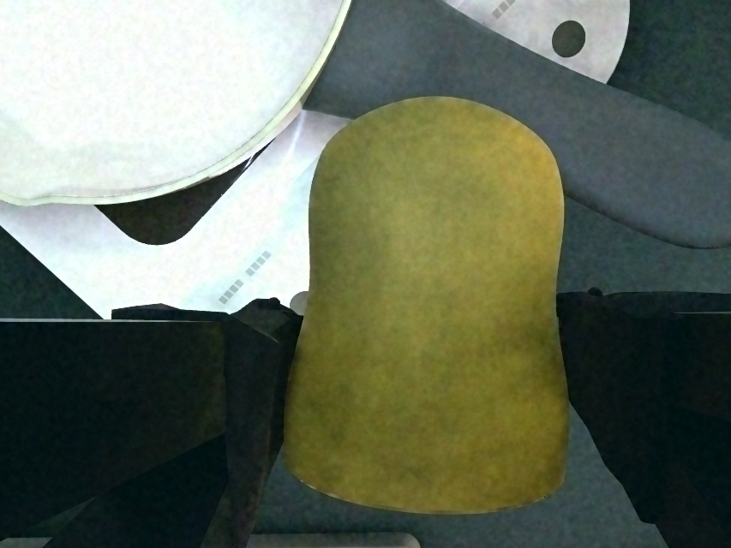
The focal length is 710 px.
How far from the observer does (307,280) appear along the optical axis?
190 millimetres

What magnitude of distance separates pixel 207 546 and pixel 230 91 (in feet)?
0.417

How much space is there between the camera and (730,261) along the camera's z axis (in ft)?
0.687

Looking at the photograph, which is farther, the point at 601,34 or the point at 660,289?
the point at 660,289

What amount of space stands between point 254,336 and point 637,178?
0.092m

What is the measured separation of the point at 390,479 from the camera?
0.071 metres

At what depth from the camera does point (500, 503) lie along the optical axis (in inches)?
2.82

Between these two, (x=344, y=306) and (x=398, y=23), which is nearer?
(x=344, y=306)

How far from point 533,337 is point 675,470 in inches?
0.74

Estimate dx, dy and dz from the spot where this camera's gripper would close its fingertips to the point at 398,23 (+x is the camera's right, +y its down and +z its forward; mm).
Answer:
(-1, -57, 45)

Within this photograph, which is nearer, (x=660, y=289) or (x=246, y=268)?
(x=246, y=268)

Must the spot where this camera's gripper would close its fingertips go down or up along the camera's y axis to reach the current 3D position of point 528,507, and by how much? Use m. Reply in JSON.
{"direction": "down", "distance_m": 0.067}

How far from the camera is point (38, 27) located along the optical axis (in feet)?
0.564

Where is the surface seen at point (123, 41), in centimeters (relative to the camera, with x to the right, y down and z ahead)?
(-5.7, -5.5, 17.1)

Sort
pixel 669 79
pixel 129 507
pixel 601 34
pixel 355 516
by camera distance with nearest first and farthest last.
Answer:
pixel 129 507, pixel 601 34, pixel 669 79, pixel 355 516

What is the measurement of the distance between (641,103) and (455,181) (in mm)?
80

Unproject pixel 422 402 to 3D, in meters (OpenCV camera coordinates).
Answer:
(0.006, 0.013, 0.070)

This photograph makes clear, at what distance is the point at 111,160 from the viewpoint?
0.565 feet

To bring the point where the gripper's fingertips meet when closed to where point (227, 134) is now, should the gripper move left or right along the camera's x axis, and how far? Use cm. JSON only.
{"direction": "left", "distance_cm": 4.0}

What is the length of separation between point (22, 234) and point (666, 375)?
0.167m

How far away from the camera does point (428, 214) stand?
71 millimetres

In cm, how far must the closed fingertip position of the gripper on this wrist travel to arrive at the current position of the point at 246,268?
9.8

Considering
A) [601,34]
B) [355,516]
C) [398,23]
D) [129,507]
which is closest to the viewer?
[129,507]

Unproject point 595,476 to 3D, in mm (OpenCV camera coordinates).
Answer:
(73, 64, 225)

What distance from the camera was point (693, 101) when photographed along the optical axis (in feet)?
0.661

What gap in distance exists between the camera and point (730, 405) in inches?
2.36

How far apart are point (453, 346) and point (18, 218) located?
0.152 meters
